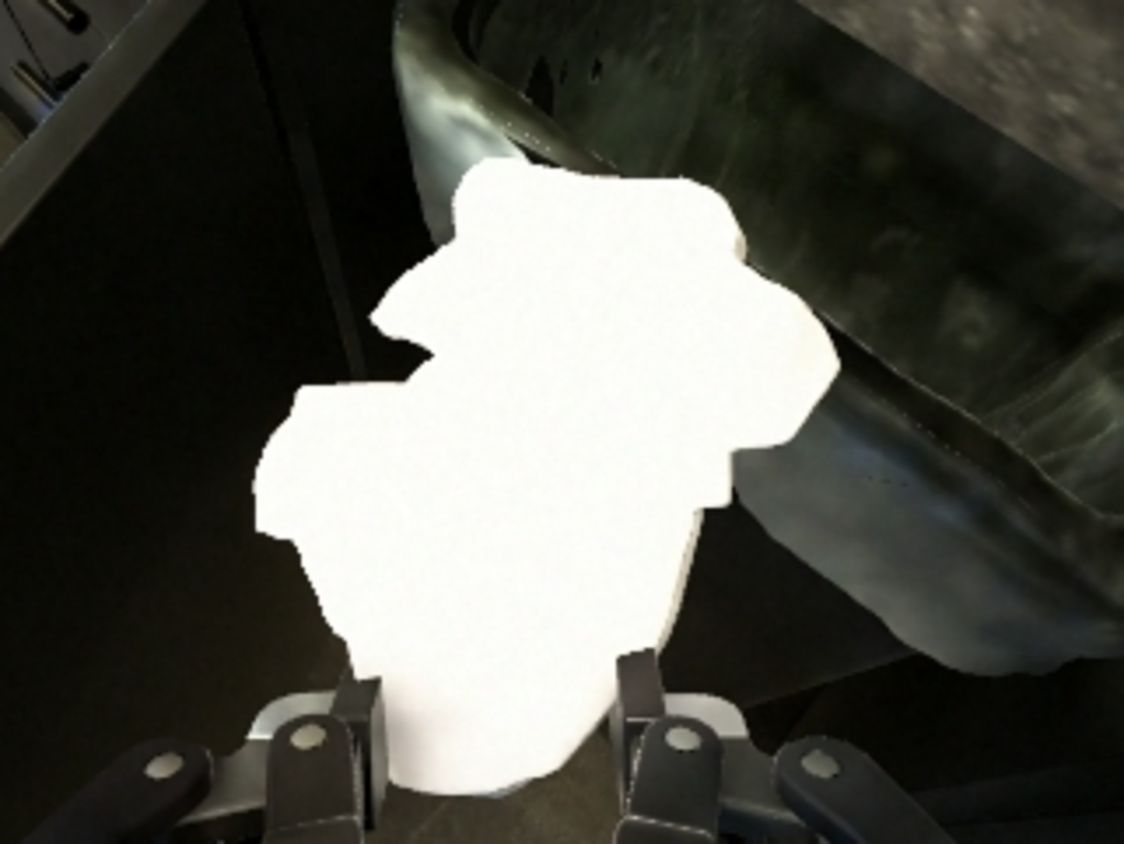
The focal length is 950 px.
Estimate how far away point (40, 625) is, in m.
0.408
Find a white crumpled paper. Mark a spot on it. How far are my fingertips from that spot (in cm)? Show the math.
Where the fingertips would meet: at (506, 639), depth: about 18.4 cm
White crumpled paper: at (502, 488), depth: about 16.5 cm
Ahead = object depth - fingertip depth = 16.5 - 18.4 = -1.9 cm
Right of the fingertips: about 0.0 cm
Down from the fingertips: about -3.2 cm
Distance = sqrt(ahead^2 + right^2 + down^2) = sqrt((-1.9)^2 + 0.0^2 + (-3.2)^2) = 3.7 cm
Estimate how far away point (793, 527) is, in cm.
40.1
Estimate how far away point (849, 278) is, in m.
0.798
